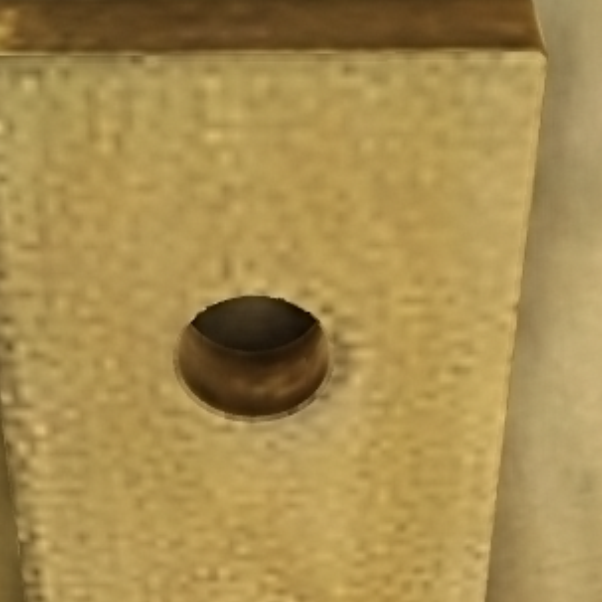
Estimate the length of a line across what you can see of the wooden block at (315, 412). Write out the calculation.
Physical span ≈ 4.1 cm
Edges: (2, 416), (506, 411)
Apparent span = √((506 − 2)² + (416 − 411)²) = 504 px
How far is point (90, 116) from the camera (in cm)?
12.6
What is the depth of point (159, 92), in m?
0.124
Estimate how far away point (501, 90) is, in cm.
12.4
